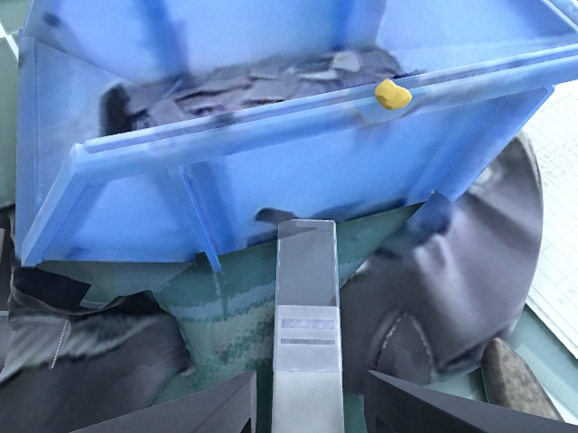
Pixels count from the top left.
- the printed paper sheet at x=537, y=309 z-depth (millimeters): 133
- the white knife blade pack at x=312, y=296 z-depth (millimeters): 124
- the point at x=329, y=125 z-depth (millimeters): 83
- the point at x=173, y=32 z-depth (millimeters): 160
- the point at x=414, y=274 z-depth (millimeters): 131
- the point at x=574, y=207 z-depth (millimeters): 153
